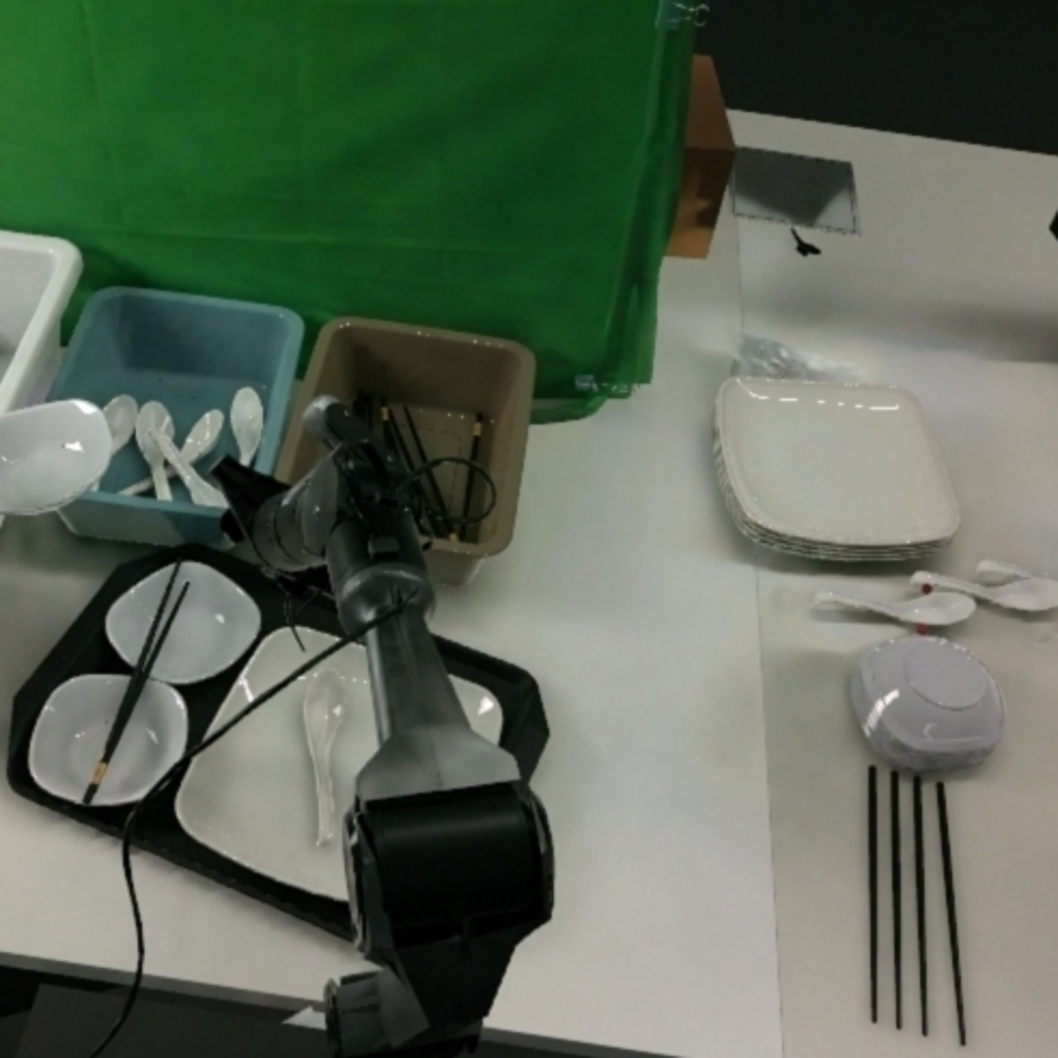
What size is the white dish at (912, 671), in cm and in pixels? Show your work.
Real size ≈ 12.0 cm
Opposite edges: (873, 705), (997, 680)
Apparent size = √((997 - 873)² + (705 - 680)²) = 126 px
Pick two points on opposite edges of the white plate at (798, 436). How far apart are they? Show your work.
Real size ≈ 24.0 cm
Opposite edges: (721, 456), (945, 469)
Apparent size = √((945 - 721)² + (469 - 456)²) = 224 px
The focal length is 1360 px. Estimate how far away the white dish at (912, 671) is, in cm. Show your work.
Distance from the camera = focal length · real size / apparent size = 1360 · 12.0 / 126 = 129.5 cm
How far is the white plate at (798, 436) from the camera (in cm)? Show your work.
Distance from the camera = focal length · real size / apparent size = 1360 · 24.0 / 224 = 145.7 cm
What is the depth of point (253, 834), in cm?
111.4
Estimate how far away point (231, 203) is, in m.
1.380
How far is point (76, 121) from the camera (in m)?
1.322
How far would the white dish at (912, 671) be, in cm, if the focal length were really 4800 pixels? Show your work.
Distance from the camera = focal length · real size / apparent size = 4800 · 12.0 / 126 = 457.1 cm
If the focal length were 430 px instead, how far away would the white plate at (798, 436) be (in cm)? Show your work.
Distance from the camera = focal length · real size / apparent size = 430 · 24.0 / 224 = 46.1 cm
